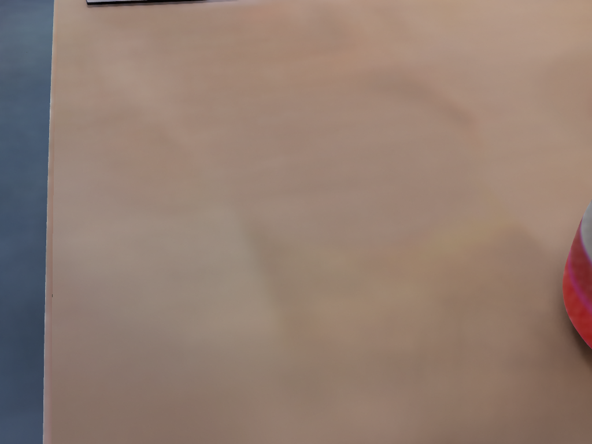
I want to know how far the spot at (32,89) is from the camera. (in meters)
1.697 m
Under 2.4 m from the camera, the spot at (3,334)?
yes
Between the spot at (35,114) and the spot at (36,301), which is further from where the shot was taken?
the spot at (35,114)
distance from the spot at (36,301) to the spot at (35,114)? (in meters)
0.597 m
